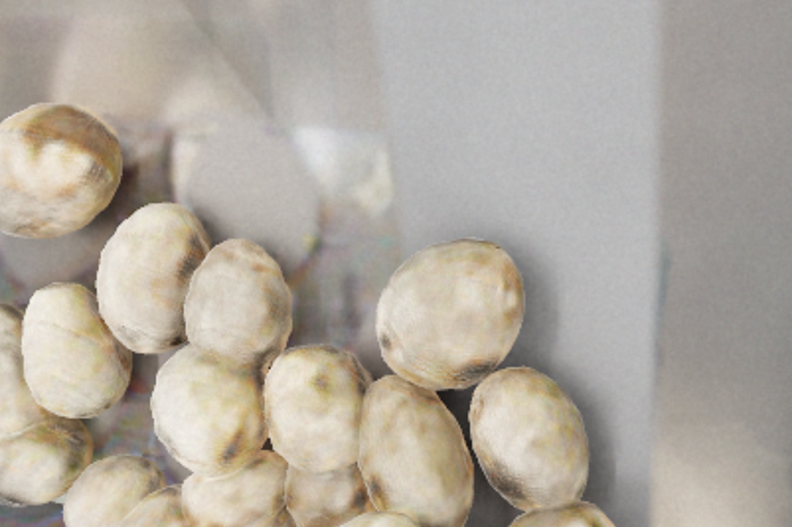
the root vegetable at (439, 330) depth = 0.186 m
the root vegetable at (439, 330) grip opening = 0.048 m
